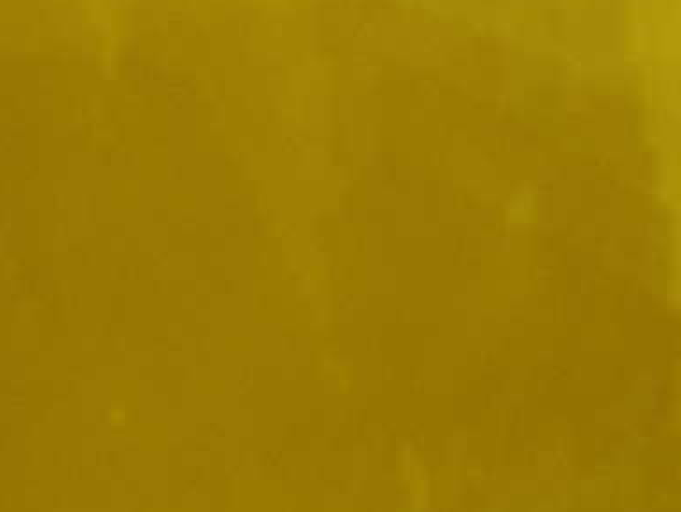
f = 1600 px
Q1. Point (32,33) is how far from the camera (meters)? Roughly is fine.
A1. 0.07m

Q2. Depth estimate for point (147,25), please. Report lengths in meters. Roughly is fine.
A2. 0.07m

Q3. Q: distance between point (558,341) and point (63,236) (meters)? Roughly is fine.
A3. 0.03m

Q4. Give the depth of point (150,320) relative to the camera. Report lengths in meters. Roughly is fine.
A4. 0.08m

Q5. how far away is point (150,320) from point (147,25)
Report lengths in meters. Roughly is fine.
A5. 0.02m

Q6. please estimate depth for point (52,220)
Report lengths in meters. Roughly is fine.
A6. 0.08m

